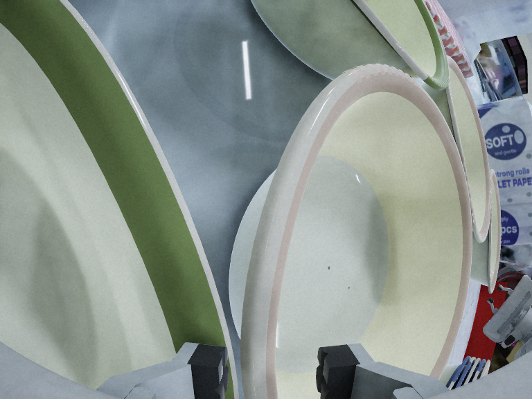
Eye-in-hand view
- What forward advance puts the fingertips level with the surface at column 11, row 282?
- 2.9 centimetres.
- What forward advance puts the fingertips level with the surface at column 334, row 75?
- 18.3 centimetres.
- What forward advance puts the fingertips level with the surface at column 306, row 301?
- 18.9 centimetres.
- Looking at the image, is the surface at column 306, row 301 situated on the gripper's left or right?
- Right.
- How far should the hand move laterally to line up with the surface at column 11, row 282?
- Left 18.3 centimetres.
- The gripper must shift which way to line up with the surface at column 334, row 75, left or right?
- Right.
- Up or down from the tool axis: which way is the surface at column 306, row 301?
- Down.
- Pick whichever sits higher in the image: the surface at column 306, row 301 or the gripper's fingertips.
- The surface at column 306, row 301.
